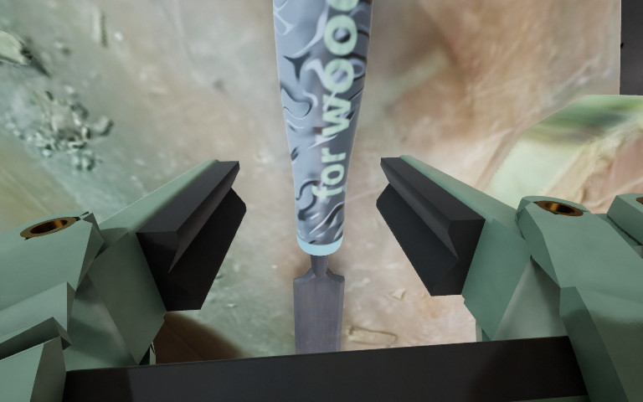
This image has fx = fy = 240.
Prompt: Work out how far the gripper fingertips are from point column 638, row 97. Use metres.
Response: Approx. 0.147 metres

Prompt: In the end effector frame, what up/down move lines me up with point column 513, row 150? Use metres.
Response: 0.004 metres up

Prompt: Which direction along each gripper axis, and how far, to get the fingertips on point column 518, row 161? Use metres.
Response: 0.111 metres to the right, 0.000 metres up and 0.022 metres forward

Prompt: By how much, and which way, is point column 513, row 150 off to the side of the gripper? Use metres.
Response: 0.113 metres to the right

